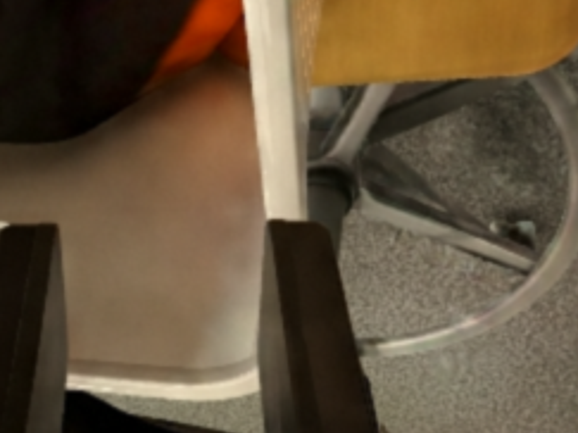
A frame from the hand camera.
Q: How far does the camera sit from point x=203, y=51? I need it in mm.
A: Roughly 291 mm from the viewpoint.
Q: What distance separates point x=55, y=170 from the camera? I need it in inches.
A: The camera is 10.8 in from point x=55, y=170.
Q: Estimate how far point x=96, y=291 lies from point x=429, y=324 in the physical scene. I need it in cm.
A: ~124.1 cm
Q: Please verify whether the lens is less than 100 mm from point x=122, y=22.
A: no
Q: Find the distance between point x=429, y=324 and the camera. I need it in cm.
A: 144.2 cm, roughly.
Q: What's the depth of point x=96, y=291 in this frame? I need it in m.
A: That's 0.237 m.
